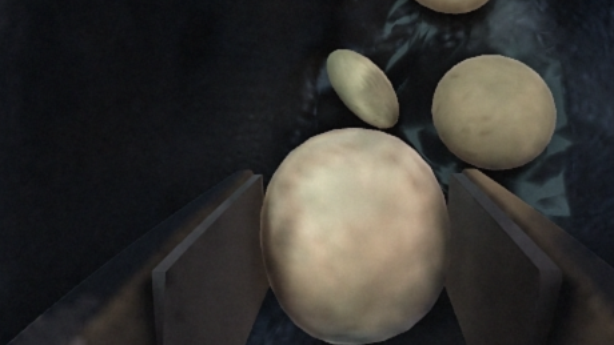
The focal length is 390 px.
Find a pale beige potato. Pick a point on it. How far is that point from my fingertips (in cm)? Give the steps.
Where the fingertips would meet: pixel (357, 228), depth ≈ 9.4 cm
Pale beige potato: pixel (349, 219), depth ≈ 7.5 cm
Ahead = object depth - fingertip depth = 7.5 - 9.4 = -1.9 cm
Right of the fingertips ≈ -0.1 cm
Down from the fingertips ≈ -0.2 cm
Total distance = sqrt(ahead^2 + right^2 + down^2) = sqrt((-1.9)^2 + (-0.1)^2 + (-0.2)^2) = 1.9 cm
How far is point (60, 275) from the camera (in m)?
0.07
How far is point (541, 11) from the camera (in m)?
0.12
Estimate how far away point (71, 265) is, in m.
0.07
